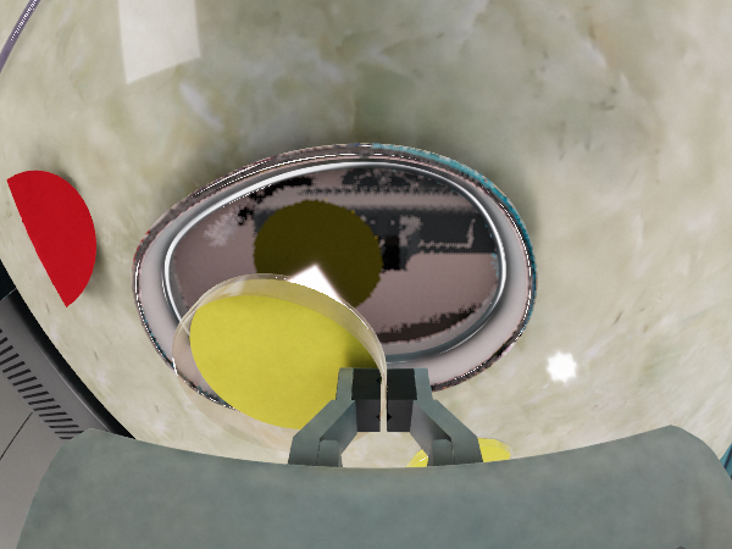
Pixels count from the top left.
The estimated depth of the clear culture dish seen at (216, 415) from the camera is 139 mm.
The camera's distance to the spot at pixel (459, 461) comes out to 84 mm.
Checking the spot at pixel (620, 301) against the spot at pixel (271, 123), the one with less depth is the spot at pixel (271, 123).
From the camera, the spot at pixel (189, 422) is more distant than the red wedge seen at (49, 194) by 96 mm.
